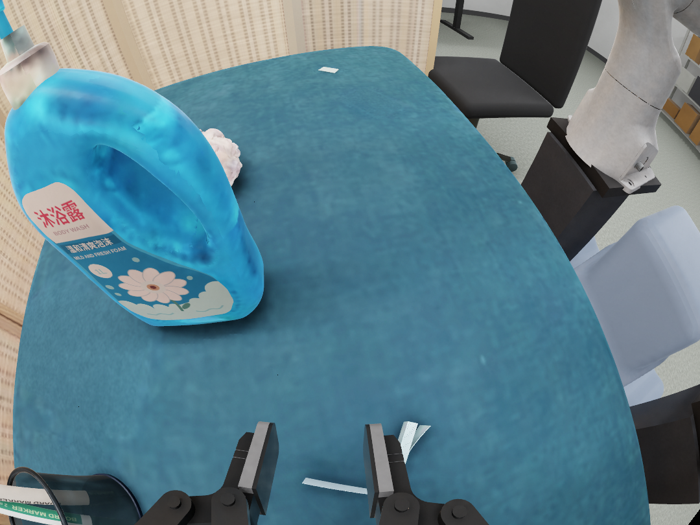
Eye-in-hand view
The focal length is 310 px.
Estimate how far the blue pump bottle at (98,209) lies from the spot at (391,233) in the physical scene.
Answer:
25.9 centimeters
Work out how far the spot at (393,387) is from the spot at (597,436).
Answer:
22.0 centimeters
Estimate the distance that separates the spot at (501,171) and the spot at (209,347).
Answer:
40.0 centimeters
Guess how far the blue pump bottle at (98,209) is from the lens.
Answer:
11.9 centimeters
